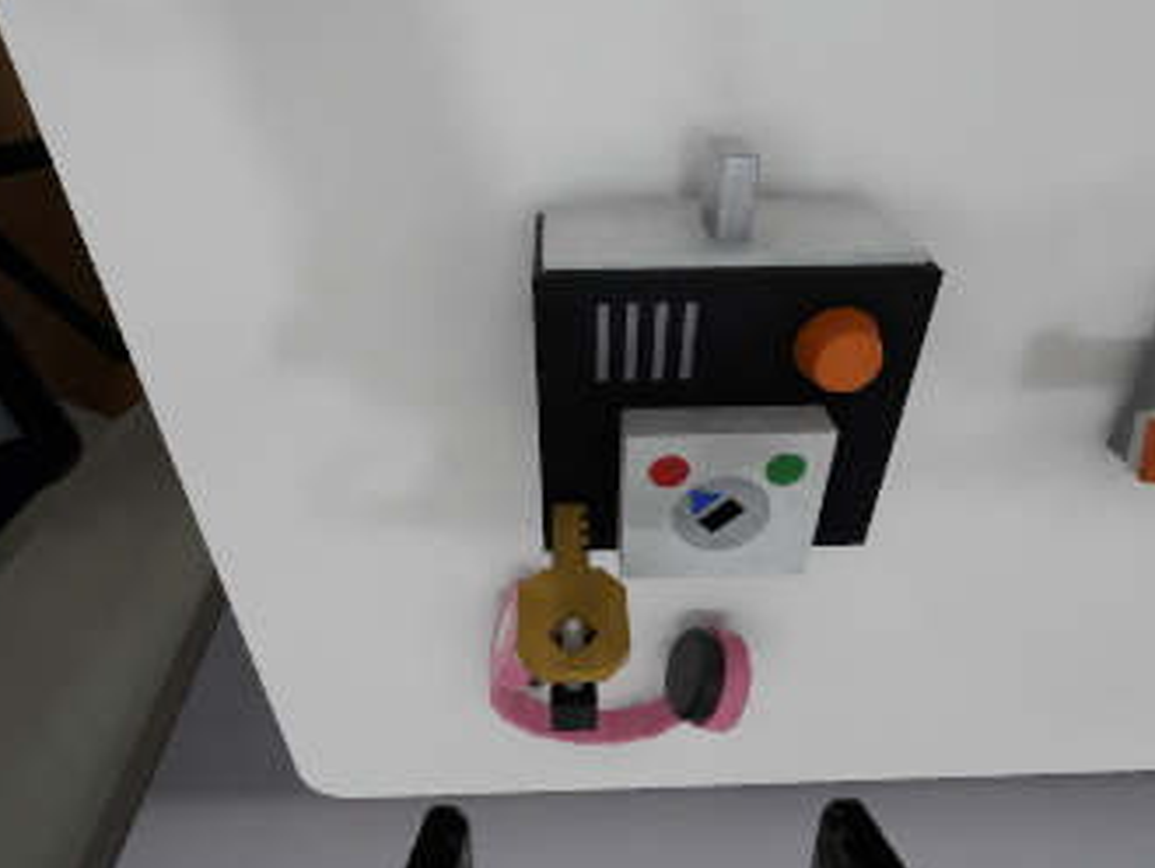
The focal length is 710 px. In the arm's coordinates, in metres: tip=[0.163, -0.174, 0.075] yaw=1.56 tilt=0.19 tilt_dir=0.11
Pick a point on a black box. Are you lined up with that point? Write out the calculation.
Black box: at (670, 428)
Where the gripper would land: (601, 429)
Gap right in the picture ≈ 0.019 m
Gap up in the picture ≈ 0.007 m
Picture right, in the arm's axes = (cos(yaw), sin(yaw)) = (cos(1.56), sin(1.56)) = (0.011, 1.000)
Picture up, in the arm's axes = (-sin(yaw), cos(yaw)) = (-1.000, 0.011)
Move = gap right · picture right + gap up · picture up = 0.019 · (0.011, 1.000) + 0.007 · (-1.000, 0.011) = (-0.007, 0.019) m
Goal = tip + move = (0.163, -0.174) + (-0.007, 0.019) = (0.156, -0.155) m
Distance to move = √((-0.007)² + 0.019²) = 0.02025 m
Lined up (within 0.02 m)? 0.02025 ≥ 0.02, so no
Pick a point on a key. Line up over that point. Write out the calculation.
Key: at (610, 638)
Where the gripper would land: (601, 429)
Gap right in the picture ≈ -0.001 m
Gap up in the picture ≈ -0.019 m
Picture right, in the arm's axes = (cos(yaw), sin(yaw)) = (cos(1.56), sin(1.56)) = (0.011, 1.000)
Picture up, in the arm's axes = (-sin(yaw), cos(yaw)) = (-1.000, 0.011)
Move = gap right · picture right + gap up · picture up = -0.001 · (0.011, 1.000) + (-0.019) · (-1.000, 0.011) = (0.019, -0.001) m
Goal = tip + move = (0.163, -0.174) + (0.019, -0.001) = (0.182, -0.175) m
Distance to move = √(0.019² + (-0.001)²) = 0.019 m
Lined up before moving (within 0.02 m)? 0.019 < 0.02, so yes
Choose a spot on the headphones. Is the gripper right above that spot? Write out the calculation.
Headphones: at (701, 652)
Where the gripper would land: (601, 429)
Gap right in the picture ≈ 0.050 m
Gap up in the picture ≈ -0.143 m
Picture right, in the arm's axes = (cos(yaw), sin(yaw)) = (cos(1.56), sin(1.56)) = (0.011, 1.000)
Picture up, in the arm's axes = (-sin(yaw), cos(yaw)) = (-1.000, 0.011)
Move = gap right · picture right + gap up · picture up = 0.050 · (0.011, 1.000) + (-0.143) · (-1.000, 0.011) = (0.144, 0.048) m
Goal = tip + move = (0.163, -0.174) + (0.144, 0.048) = (0.307, -0.126) m
Distance to move = √(0.144² + 0.048²) = 0.152 m
Lined up (within 0.02 m)? 0.152 ≥ 0.02, so no
